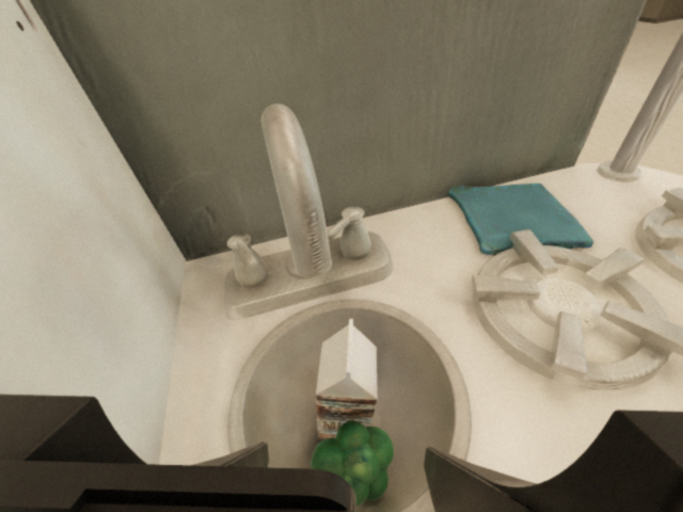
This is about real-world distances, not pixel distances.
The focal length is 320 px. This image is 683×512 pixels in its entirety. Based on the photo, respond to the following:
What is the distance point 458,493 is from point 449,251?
9.02 inches

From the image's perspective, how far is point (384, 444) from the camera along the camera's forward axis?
0.667 ft

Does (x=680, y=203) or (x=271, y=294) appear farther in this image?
(x=680, y=203)

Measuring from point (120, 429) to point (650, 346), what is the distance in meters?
0.33

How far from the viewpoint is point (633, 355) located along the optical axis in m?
0.21

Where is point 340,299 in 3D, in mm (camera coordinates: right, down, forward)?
(0, 37, 277)

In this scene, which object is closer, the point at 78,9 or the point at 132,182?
the point at 78,9

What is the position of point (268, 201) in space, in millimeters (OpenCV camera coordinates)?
(-72, -54, 317)

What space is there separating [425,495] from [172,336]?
211 mm

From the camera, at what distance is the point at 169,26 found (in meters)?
0.21

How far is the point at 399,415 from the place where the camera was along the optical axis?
252mm

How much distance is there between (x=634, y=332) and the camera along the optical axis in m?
0.21

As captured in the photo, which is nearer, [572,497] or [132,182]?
[572,497]

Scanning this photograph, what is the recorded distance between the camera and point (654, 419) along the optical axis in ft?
0.15

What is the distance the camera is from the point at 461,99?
30.1cm

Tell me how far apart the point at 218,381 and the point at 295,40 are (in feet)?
0.84

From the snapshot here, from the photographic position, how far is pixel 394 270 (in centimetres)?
29.6
